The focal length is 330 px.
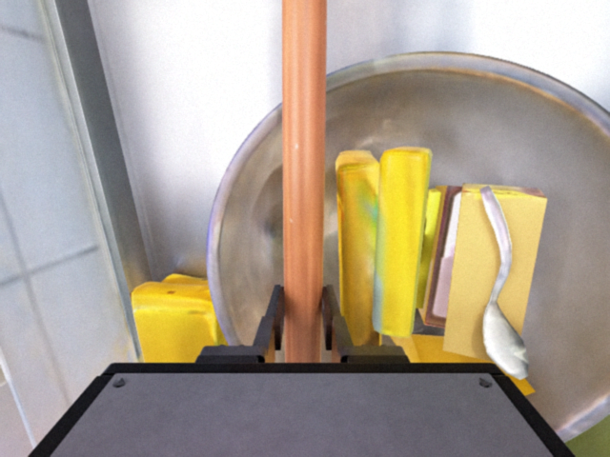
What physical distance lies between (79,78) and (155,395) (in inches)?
13.26

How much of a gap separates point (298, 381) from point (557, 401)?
22.7cm

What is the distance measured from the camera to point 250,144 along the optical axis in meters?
0.225

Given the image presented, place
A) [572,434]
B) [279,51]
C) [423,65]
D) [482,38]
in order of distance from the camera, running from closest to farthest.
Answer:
[423,65], [572,434], [482,38], [279,51]

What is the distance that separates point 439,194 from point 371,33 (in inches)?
5.76

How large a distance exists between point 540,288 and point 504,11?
0.220m

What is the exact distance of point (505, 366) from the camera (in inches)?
8.70

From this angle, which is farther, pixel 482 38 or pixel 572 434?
pixel 482 38

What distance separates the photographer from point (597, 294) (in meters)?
0.235

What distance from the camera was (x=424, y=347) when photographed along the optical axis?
11.67 inches

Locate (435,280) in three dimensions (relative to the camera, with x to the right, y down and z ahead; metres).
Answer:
(0.107, 0.043, 0.272)

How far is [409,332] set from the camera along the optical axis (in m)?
0.236

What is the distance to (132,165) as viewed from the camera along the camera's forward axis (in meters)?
0.370

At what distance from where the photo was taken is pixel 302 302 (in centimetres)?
20.0

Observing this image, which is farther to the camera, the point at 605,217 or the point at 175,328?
the point at 175,328

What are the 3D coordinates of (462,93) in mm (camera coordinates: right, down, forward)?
(110, -94, 231)

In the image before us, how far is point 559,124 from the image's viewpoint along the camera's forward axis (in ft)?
0.655
